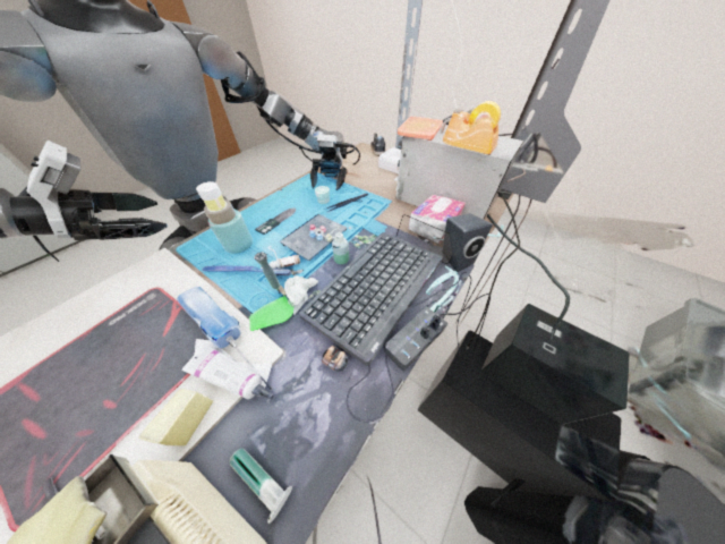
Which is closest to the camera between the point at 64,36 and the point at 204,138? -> The point at 64,36.
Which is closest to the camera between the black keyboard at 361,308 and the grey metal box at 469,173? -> The black keyboard.
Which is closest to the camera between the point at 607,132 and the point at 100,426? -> The point at 100,426.
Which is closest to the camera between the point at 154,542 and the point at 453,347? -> The point at 154,542.
